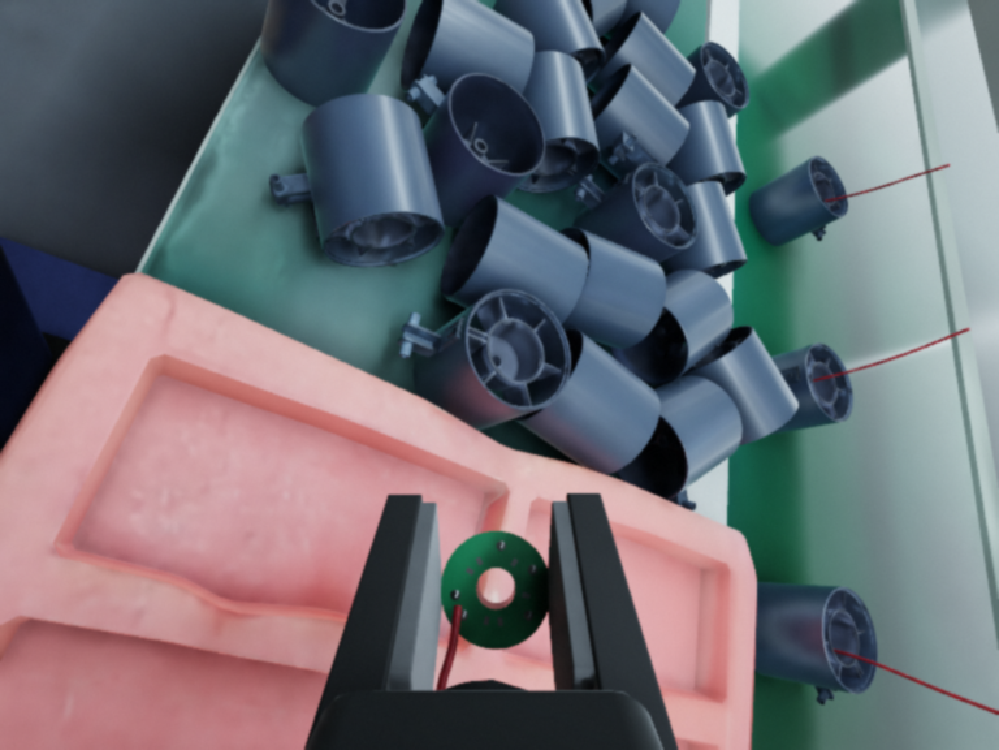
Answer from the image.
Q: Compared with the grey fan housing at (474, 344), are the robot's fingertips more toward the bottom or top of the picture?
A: The robot's fingertips are nearer the bottom of the picture than the grey fan housing at (474, 344).
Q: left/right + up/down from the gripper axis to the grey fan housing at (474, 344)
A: It's 1.0 centimeters to the left and 1.2 centimeters down.
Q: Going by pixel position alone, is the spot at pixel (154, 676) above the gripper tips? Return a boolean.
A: False.
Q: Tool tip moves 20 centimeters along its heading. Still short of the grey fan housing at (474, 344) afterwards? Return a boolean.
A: False
